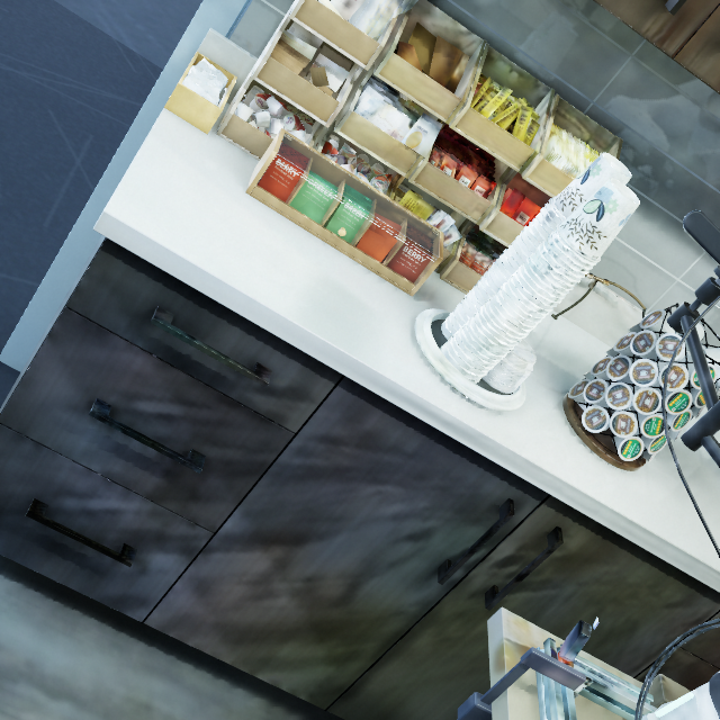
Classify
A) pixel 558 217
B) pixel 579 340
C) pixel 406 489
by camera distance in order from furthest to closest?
pixel 579 340 > pixel 406 489 > pixel 558 217

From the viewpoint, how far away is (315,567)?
201.0 cm

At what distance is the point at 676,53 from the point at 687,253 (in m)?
0.641

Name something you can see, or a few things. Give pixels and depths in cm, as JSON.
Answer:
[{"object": "drawer", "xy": [45, 525], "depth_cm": 199.4}, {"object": "cabinet door", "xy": [429, 513], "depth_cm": 191.9}, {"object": "wooden tea box", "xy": [401, 252], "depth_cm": 194.2}]

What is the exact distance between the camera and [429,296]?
6.677 ft

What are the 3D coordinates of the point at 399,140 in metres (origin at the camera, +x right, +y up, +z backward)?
(0.074, 0.408, -2.008)

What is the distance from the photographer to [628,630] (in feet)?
6.730

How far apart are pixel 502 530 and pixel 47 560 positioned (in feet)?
2.803

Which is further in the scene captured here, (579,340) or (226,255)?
(579,340)

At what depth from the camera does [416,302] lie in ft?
6.524

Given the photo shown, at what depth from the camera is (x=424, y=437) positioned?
1825 millimetres

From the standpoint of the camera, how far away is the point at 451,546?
77.14 inches

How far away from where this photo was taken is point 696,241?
1.350 metres

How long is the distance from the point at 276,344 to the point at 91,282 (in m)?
0.305

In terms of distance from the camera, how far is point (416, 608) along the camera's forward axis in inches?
80.83

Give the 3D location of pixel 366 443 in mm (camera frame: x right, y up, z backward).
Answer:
(11, -143, -1841)

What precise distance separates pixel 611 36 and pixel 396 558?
1.049 m

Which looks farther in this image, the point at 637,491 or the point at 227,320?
the point at 637,491
